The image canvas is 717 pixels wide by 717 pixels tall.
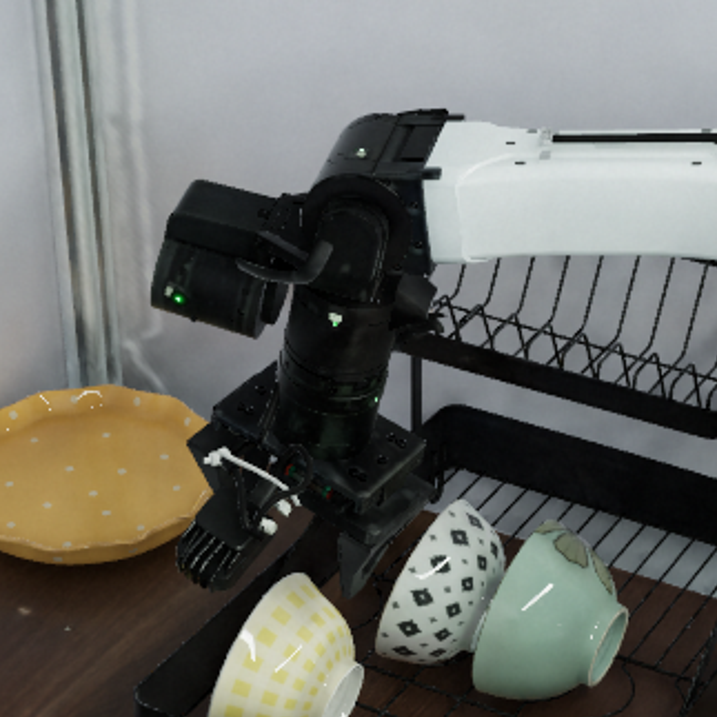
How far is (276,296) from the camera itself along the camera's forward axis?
4.308ft

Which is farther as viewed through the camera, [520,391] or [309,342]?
[520,391]

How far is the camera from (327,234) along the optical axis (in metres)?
1.25

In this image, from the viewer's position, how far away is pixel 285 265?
4.272ft

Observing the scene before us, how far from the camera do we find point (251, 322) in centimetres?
131.0

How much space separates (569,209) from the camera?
4.044ft

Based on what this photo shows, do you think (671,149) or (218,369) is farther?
(218,369)

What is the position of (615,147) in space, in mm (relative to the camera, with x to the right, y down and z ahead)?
(124, -102, 1230)

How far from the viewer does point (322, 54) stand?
1.67 meters

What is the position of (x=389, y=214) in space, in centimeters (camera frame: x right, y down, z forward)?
(1.5, -7.1, 124.7)

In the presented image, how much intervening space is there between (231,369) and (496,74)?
0.35 metres

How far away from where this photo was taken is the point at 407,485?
54.82 inches

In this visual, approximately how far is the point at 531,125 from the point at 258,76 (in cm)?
20.1

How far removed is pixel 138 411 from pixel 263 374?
42.4cm

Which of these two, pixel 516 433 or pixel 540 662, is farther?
pixel 516 433

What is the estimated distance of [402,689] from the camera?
5.069 ft

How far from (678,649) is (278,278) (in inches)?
18.42
